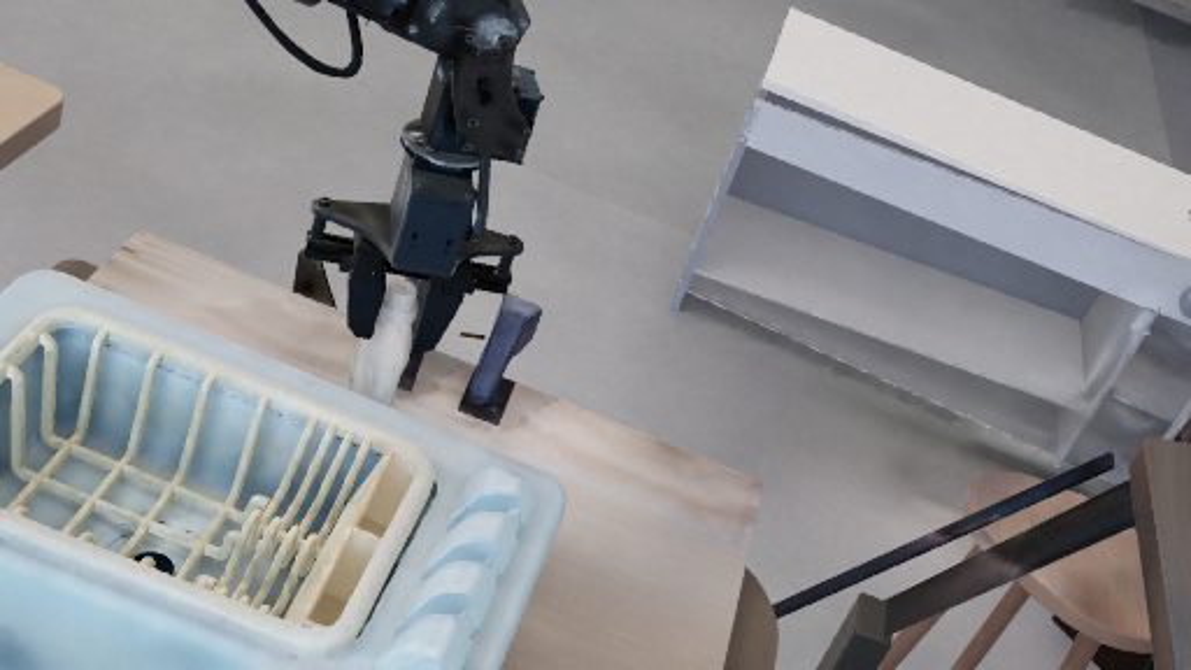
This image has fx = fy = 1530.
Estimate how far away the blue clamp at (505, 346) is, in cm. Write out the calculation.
Physical size ≈ 7.3 cm
Endpoints: (477, 418), (524, 300)
Size in pixels = √((524 - 477)² + (418 - 300)²) = 127 px
Distance from the camera = focal length · physical size / size in pixels = 1530 · 7.3 / 127 = 87.9 cm
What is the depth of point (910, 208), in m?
2.135
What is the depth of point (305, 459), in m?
0.673
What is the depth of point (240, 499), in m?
0.686
